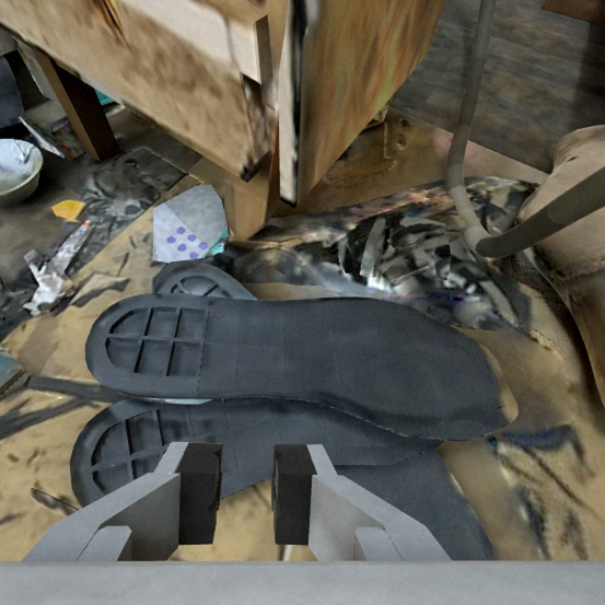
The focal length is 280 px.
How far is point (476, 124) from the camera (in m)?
0.389
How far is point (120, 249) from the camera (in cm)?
25.4
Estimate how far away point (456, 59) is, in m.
0.474
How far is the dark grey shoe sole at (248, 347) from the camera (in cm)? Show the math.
Real span ≈ 29.1 cm
Opposite edges: (92, 327), (506, 382)
Span in the image = √((506 - 92)² + (382 - 327)²) = 418 px
Depth = focal length · real span / span in the image = 280 · 29.1 / 418 = 19.5 cm
